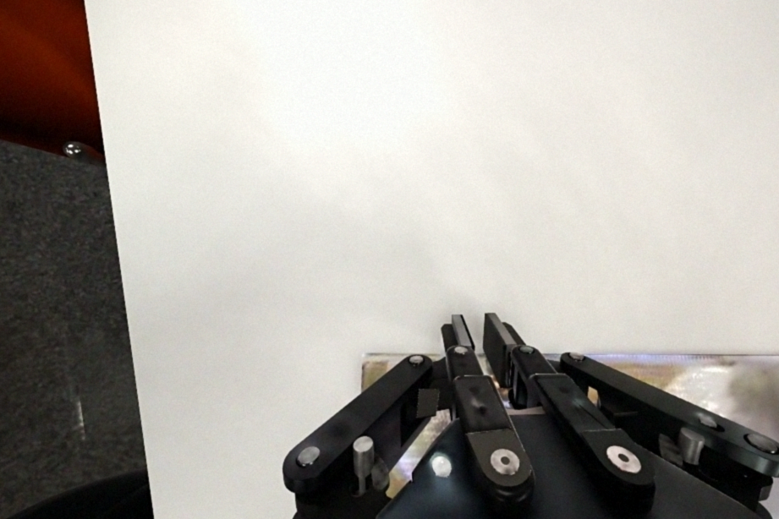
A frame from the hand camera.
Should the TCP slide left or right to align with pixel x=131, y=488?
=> left
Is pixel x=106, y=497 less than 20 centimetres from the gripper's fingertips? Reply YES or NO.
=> NO
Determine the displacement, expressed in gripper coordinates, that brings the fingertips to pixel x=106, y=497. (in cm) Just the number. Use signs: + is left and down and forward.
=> 34.5, 21.9, 9.9
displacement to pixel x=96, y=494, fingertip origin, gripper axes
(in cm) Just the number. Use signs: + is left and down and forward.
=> 35.6, 21.7, 10.1
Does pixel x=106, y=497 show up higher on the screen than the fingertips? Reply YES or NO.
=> NO
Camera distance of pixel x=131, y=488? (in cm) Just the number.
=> 30.8
